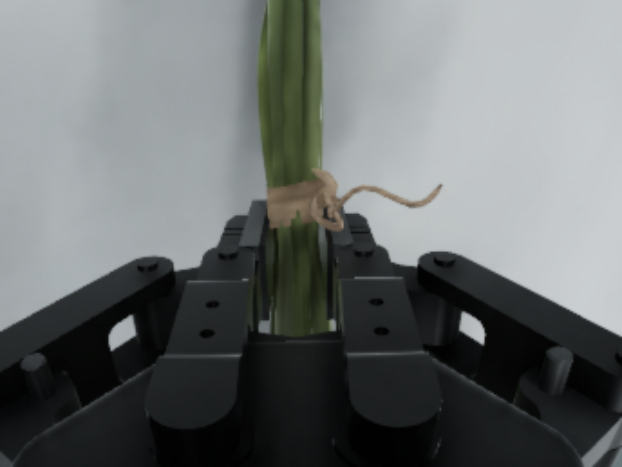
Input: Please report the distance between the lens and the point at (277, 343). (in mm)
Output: 88 millimeters
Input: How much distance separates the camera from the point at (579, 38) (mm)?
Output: 220 millimeters
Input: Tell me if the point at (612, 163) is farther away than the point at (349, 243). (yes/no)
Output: yes
